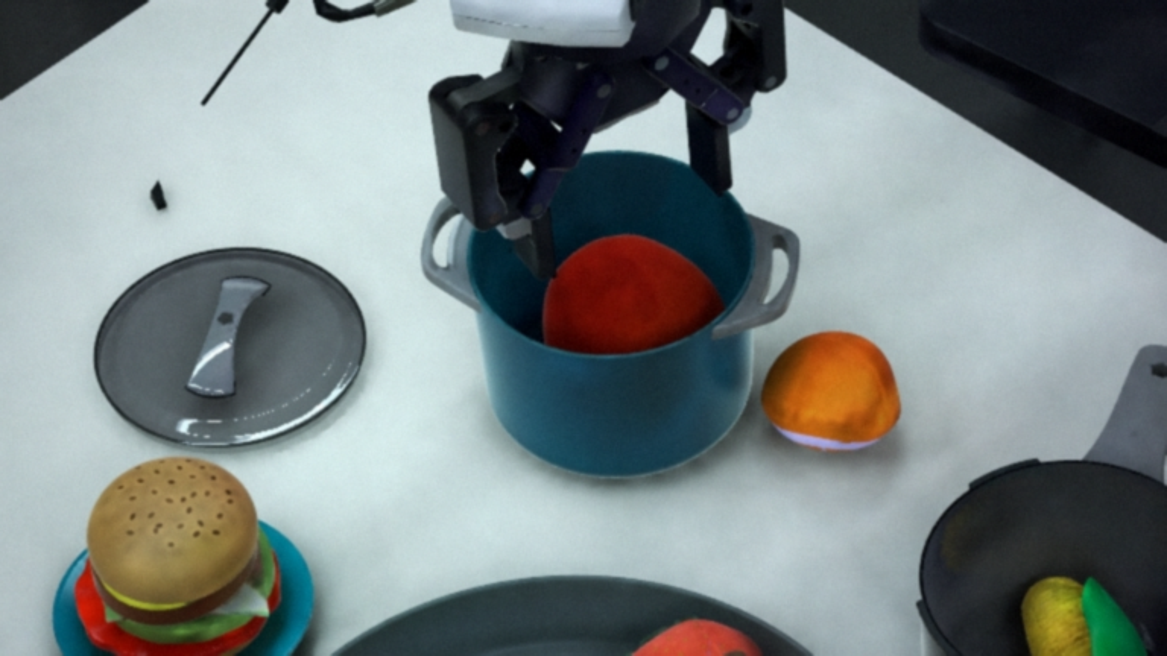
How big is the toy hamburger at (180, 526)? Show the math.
Real span ~ 6.6 cm
Endpoints: (94, 569), (249, 492)
Span in pixels = sqrt((249 - 94)**2 + (569 - 492)**2) = 173 px
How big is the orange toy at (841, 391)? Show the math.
Real span ~ 5.4 cm
Endpoints: (761, 391), (898, 391)
Span in pixels = 898 - 761 = 137 px
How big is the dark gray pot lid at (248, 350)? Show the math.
Real span ~ 11.1 cm
Endpoints: (94, 350), (364, 350)
Span in pixels = 364 - 94 = 270 px
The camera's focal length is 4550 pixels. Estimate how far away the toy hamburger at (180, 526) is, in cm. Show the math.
Distance from the camera = focal length * real span / span in pixels = 4550 * 6.6 / 173 = 173.6 cm
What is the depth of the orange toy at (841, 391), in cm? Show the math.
Distance from the camera = focal length * real span / span in pixels = 4550 * 5.4 / 137 = 179.3 cm
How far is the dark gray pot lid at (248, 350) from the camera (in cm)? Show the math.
Distance from the camera = focal length * real span / span in pixels = 4550 * 11.1 / 270 = 187.1 cm
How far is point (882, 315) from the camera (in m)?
1.86
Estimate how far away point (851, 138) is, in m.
1.94
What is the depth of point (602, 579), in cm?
172.6
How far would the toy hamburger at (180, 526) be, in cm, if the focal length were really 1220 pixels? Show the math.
Distance from the camera = focal length * real span / span in pixels = 1220 * 6.6 / 173 = 46.5 cm
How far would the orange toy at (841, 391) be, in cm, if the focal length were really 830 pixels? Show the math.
Distance from the camera = focal length * real span / span in pixels = 830 * 5.4 / 137 = 32.7 cm
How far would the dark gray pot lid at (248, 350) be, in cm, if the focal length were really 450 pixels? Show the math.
Distance from the camera = focal length * real span / span in pixels = 450 * 11.1 / 270 = 18.5 cm
